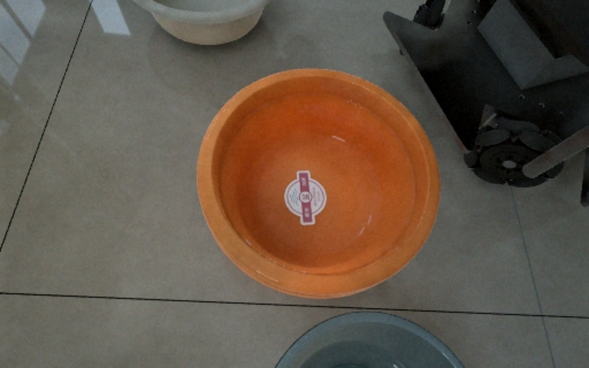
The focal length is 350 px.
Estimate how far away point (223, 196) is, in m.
0.445
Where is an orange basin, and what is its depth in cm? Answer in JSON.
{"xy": [318, 162], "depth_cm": 56.0}
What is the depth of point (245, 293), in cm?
50.6
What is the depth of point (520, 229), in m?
0.594
